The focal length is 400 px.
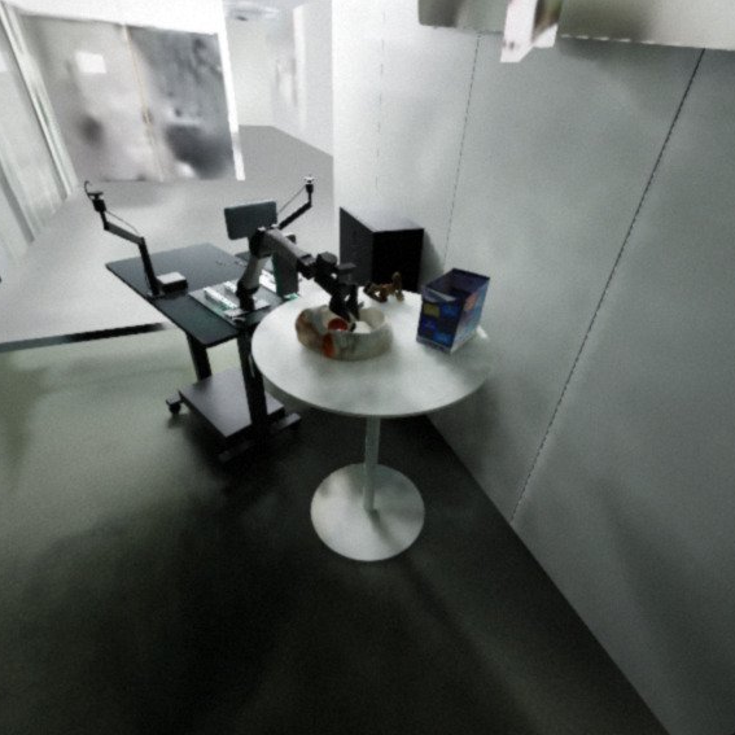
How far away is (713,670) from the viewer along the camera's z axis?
1.21 m

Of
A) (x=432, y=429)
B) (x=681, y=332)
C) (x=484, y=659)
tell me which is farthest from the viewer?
(x=432, y=429)

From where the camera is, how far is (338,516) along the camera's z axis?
6.893 feet

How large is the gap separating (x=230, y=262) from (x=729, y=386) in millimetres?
2282

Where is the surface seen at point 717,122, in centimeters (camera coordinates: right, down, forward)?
(86.6, -60.5, 97.1)

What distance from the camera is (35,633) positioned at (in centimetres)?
163.8

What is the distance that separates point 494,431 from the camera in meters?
2.07

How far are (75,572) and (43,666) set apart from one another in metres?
0.37

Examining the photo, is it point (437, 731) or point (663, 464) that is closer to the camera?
point (663, 464)

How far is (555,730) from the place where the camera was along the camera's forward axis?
55.63 inches

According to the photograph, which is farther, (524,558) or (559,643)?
(524,558)

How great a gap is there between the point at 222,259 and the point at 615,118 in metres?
1.98

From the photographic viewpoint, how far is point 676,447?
120.4 cm

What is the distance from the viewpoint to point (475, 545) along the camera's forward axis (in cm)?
200.0

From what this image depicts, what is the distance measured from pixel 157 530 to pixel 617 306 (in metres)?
2.24

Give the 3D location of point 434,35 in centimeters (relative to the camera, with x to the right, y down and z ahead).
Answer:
(32.6, -160.0, 194.7)

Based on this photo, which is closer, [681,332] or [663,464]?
[681,332]

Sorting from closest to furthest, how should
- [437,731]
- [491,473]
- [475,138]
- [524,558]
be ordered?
[437,731]
[475,138]
[524,558]
[491,473]

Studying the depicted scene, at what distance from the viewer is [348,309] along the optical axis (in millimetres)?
1446

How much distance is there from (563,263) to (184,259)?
6.520ft

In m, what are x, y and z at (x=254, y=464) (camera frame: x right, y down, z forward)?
(-0.664, 0.575, 2.384)

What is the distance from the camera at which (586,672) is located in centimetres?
156.1

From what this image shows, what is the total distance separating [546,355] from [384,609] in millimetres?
1296
